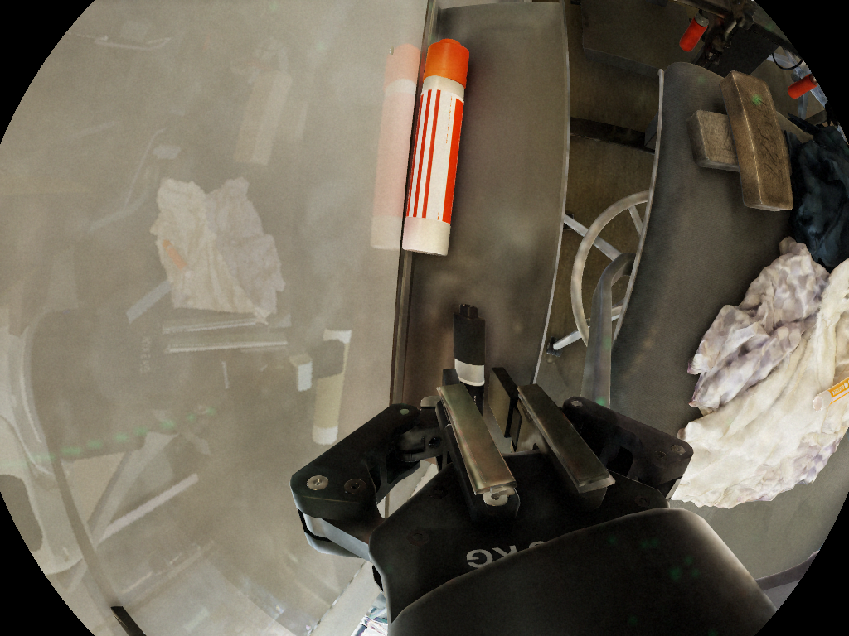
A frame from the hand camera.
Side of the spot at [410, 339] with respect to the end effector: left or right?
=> Left.
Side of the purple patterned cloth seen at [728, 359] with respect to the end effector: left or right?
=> Right.
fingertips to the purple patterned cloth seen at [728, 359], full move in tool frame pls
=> 10.9 inches to the right; 0.6 inches down; 1.2 inches forward.
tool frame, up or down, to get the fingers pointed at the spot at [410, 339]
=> Up.
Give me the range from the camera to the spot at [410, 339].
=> 7.5 inches.
